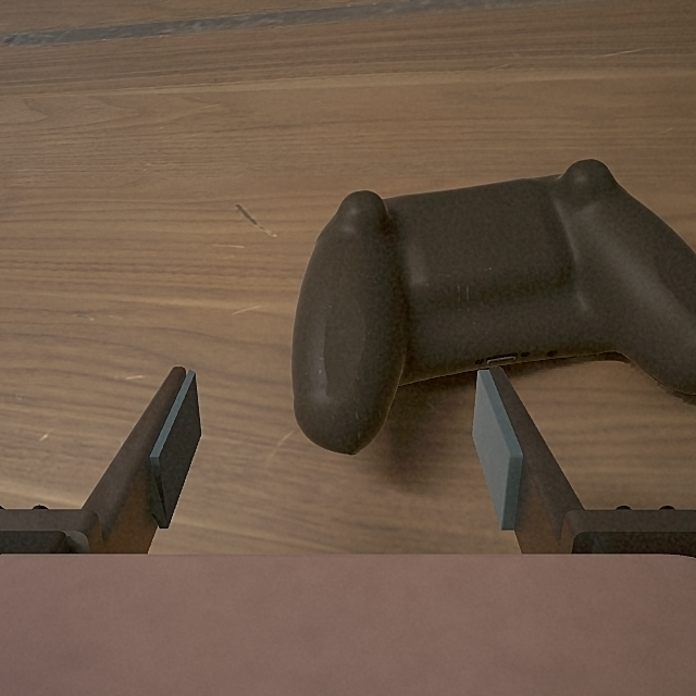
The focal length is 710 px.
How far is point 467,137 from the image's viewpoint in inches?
14.87

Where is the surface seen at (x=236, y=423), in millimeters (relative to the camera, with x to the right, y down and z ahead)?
(-47, 32, 298)

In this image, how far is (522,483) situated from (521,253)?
13.0 cm

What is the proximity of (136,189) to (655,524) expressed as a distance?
359 millimetres

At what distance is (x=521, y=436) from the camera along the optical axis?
0.535ft

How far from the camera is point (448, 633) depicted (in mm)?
96

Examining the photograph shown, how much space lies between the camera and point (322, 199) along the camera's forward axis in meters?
0.372

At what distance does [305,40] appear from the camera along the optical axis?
1.543 ft

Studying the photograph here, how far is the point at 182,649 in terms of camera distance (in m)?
0.093

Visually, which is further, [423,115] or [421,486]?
[423,115]

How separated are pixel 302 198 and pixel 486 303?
0.146 m

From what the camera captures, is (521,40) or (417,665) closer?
(417,665)

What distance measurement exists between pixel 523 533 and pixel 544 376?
13.4 cm

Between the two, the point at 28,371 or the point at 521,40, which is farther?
the point at 521,40

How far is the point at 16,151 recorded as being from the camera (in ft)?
1.515

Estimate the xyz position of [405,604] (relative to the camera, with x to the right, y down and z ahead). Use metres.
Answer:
(0.008, 0.037, 0.101)

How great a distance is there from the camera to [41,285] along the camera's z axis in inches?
14.84

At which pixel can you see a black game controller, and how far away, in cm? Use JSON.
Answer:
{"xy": [349, 363], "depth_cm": 23.3}
